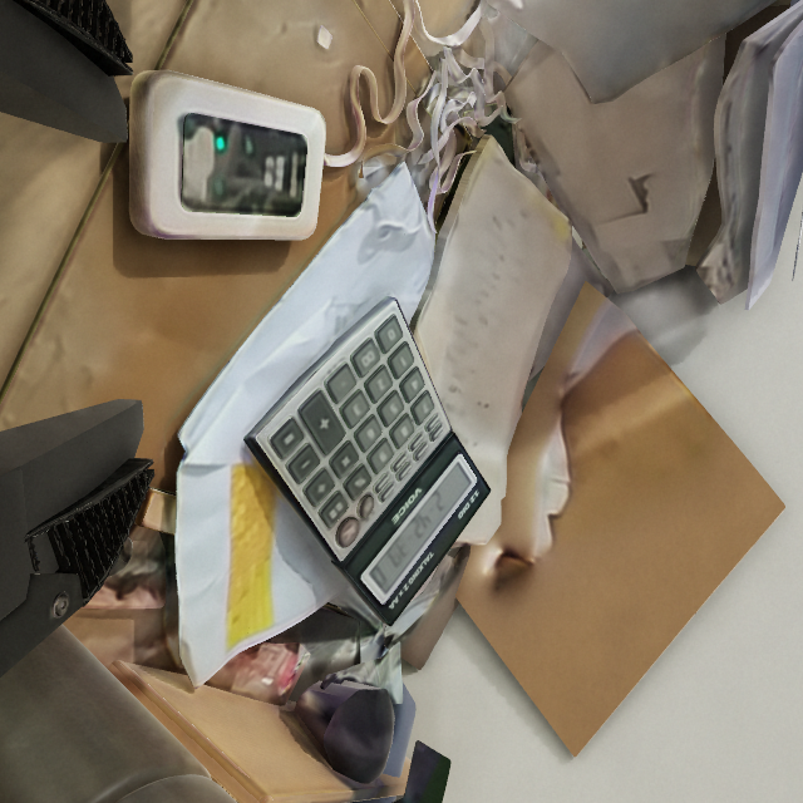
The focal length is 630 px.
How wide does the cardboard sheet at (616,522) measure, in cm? 18.5 cm.
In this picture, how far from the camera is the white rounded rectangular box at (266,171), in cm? 28.2 cm.
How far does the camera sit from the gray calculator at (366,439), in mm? 386 mm.
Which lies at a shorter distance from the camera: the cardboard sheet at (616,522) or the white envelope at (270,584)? The white envelope.
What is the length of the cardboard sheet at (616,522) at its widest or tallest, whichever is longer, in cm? 26.3 cm.
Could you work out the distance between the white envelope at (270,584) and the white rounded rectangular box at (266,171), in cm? 23.6 cm.
